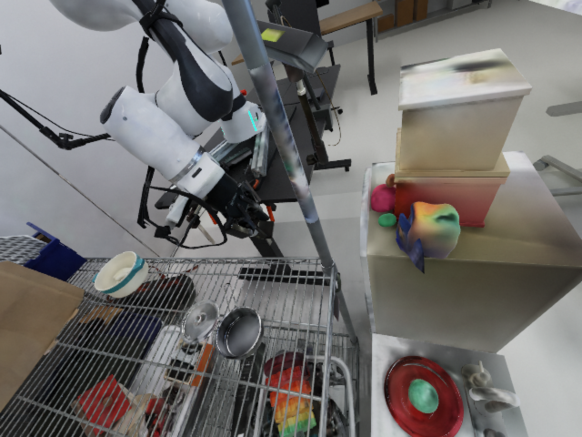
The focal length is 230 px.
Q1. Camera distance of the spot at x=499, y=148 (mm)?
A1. 274 millimetres

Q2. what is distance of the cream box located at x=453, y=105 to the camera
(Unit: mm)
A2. 257 millimetres

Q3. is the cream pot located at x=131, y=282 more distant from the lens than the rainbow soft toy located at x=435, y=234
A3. yes

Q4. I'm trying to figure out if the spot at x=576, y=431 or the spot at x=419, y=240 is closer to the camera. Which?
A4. the spot at x=419, y=240

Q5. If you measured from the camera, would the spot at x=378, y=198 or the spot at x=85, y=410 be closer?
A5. the spot at x=378, y=198

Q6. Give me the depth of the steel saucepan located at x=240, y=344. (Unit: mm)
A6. 470 millimetres

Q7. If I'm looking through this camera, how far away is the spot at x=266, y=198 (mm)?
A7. 712 millimetres

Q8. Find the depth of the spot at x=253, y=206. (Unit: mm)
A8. 525 millimetres

